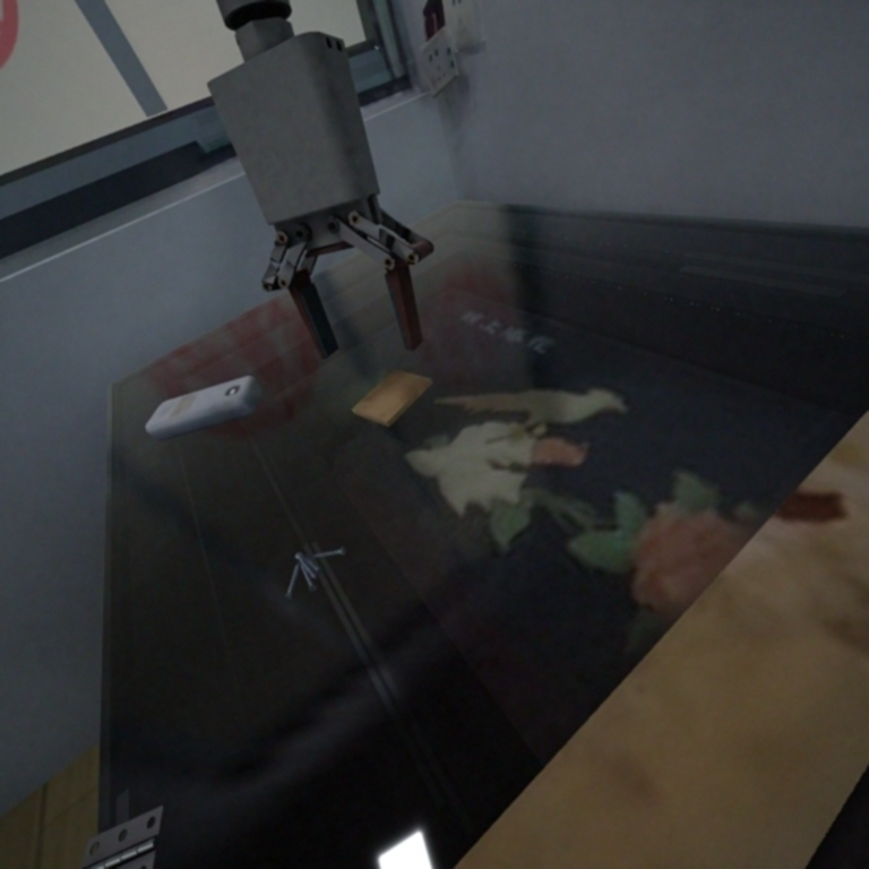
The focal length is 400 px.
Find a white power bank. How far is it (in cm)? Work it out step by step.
Pixel: (196, 409)
Endpoints: (145, 426), (261, 392)
Size in the image = sqrt((261 - 145)**2 + (426 - 392)**2) = 121 px
Actual size ~ 15.6 cm
Depth = focal length * actual size / size in the image = 400 * 15.6 / 121 = 51.6 cm
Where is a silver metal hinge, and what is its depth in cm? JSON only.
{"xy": [142, 845], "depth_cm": 22.9}
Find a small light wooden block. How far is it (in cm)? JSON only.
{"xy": [388, 405], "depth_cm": 45.3}
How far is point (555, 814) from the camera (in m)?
0.18
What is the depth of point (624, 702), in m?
0.20
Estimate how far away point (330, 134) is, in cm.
24.0
